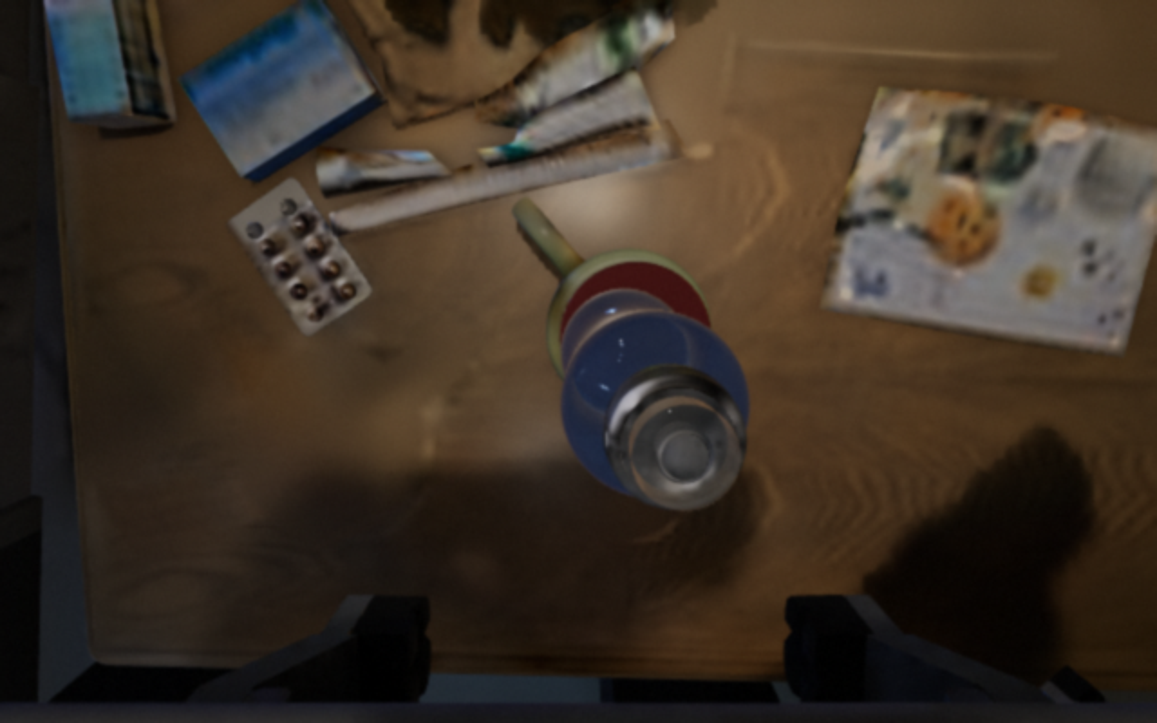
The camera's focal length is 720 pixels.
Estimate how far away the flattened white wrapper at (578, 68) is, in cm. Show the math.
True span ≈ 14.1 cm
Edge pixels: (493, 125), (672, 8)
Span in the image = sqrt((672 - 493)^2 + (125 - 8)^2) = 214 px
Depth = focal length * true span / span in the image = 720 * 14.1 / 214 = 47.4 cm
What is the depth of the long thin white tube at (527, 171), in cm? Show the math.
True span ≈ 24.3 cm
Edge pixels: (331, 217), (679, 137)
Span in the image = sqrt((679 - 331)^2 + (217 - 137)^2) = 357 px
Depth = focal length * true span / span in the image = 720 * 24.3 / 357 = 49.0 cm
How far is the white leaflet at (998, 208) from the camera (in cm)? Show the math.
True span ≈ 16.2 cm
Edge pixels: (976, 337), (1018, 99)
Span in the image = sqrt((1018 - 976)^2 + (337 - 99)^2) = 242 px
Depth = focal length * true span / span in the image = 720 * 16.2 / 242 = 48.2 cm
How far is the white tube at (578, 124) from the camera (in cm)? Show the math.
True span ≈ 11.7 cm
Edge pixels: (485, 162), (648, 97)
Span in the image = sqrt((648 - 485)^2 + (162 - 97)^2) = 175 px
Depth = focal length * true span / span in the image = 720 * 11.7 / 175 = 48.1 cm
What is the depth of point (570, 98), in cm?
47.3
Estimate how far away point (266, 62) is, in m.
0.45
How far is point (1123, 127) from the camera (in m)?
0.49
